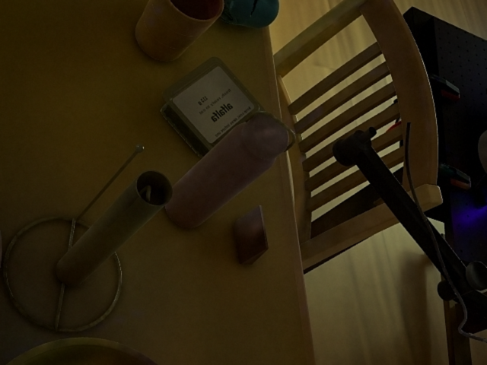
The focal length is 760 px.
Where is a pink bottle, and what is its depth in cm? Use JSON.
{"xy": [205, 184], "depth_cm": 103.2}
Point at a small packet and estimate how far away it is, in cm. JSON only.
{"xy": [251, 246], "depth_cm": 113.2}
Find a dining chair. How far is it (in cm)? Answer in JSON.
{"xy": [422, 146], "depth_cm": 133.3}
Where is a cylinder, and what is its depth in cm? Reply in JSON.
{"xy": [159, 188], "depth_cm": 82.7}
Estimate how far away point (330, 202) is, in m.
2.310
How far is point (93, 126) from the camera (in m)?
1.128
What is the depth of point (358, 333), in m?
2.157
